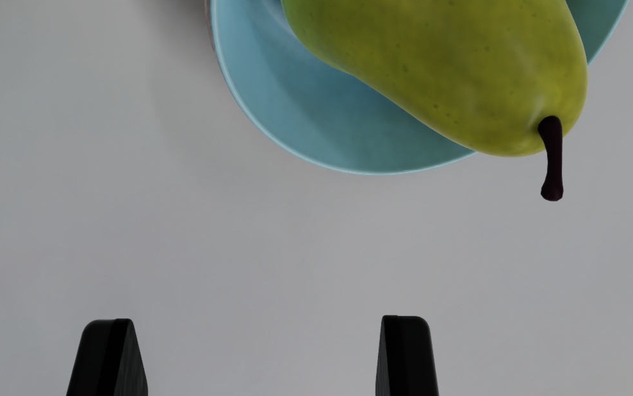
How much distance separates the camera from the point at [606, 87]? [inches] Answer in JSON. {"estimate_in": 12.8}
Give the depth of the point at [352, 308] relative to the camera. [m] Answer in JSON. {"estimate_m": 0.372}
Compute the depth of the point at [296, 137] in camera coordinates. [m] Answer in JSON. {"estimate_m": 0.233}
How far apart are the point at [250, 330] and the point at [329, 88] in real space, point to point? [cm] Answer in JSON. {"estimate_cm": 14.5}
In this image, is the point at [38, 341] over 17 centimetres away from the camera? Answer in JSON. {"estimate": true}
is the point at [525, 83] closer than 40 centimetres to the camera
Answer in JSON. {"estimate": true}
